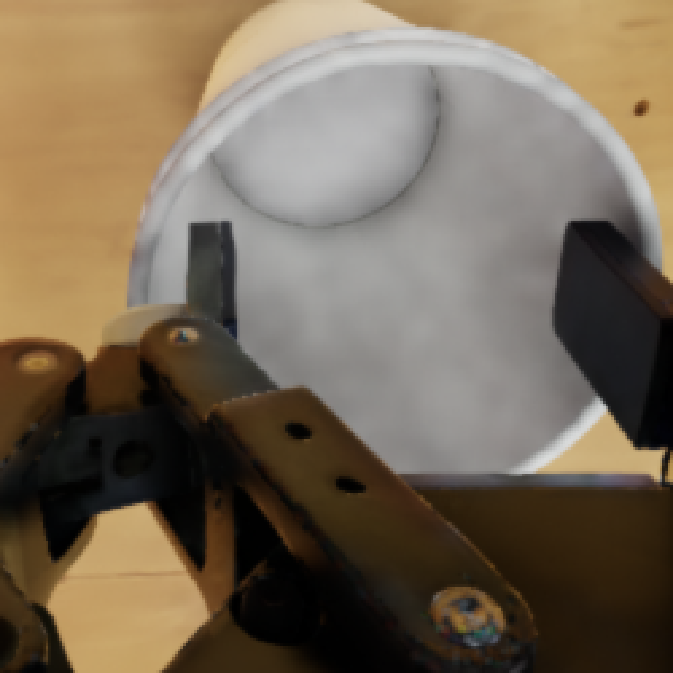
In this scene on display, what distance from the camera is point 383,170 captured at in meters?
0.260

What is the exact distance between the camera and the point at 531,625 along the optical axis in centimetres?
8.2

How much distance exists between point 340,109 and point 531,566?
17.3cm

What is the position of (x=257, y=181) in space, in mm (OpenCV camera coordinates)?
(-21, -41, 257)

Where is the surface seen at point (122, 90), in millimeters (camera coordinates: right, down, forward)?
(-58, -67, 256)

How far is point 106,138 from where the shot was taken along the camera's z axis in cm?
26.3

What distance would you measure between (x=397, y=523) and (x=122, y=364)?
0.170 feet

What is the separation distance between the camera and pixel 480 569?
8.6cm

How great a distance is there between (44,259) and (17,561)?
18.7 centimetres

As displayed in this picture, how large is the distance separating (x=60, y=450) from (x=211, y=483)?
2.2cm

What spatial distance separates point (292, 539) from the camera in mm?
93

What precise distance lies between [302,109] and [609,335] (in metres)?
0.119

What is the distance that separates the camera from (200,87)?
259mm

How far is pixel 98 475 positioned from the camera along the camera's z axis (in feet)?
0.405

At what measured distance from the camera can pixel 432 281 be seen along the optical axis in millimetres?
234

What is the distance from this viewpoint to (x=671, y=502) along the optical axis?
106 millimetres

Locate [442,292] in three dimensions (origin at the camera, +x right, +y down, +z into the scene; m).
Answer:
(0.024, -0.011, 0.229)
